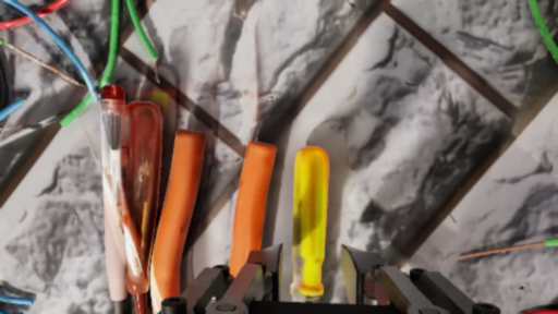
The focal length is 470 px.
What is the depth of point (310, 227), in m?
0.229
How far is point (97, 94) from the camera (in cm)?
24.1
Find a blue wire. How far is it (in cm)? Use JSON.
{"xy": [43, 25], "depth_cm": 23.2}
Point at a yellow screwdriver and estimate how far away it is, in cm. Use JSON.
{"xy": [303, 256], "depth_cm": 23.1}
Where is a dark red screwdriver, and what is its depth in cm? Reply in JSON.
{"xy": [136, 217], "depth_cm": 23.1}
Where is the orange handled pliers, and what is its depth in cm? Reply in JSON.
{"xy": [182, 188], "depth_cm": 23.0}
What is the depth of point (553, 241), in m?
0.234
